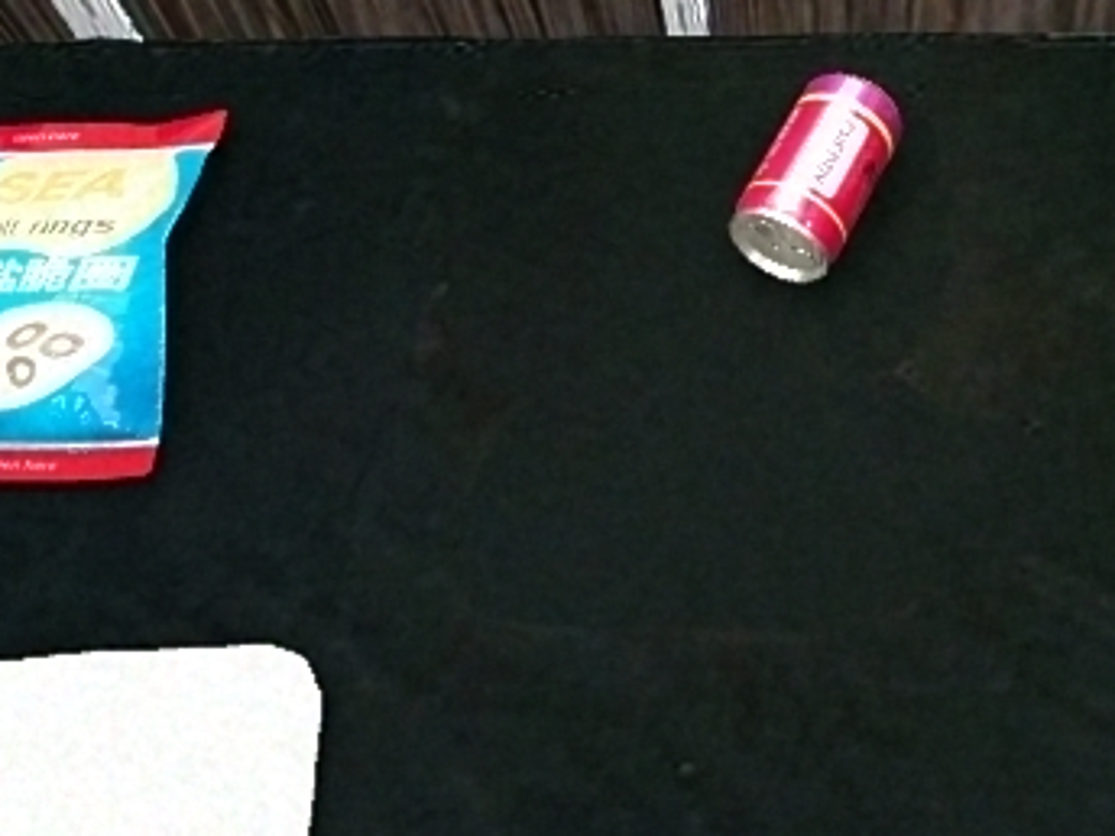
How much does the red drink can measure along its longest side? Reply in plain English. -> At its longest, the red drink can measures roughly 10.1 cm.
Do you know how wide the red drink can is? Reply in plain English. -> The red drink can is roughly 5.0 cm across.
please estimate depth for the red drink can
Reply in plain English. -> The red drink can has a depth from the camera of 59.9 cm.
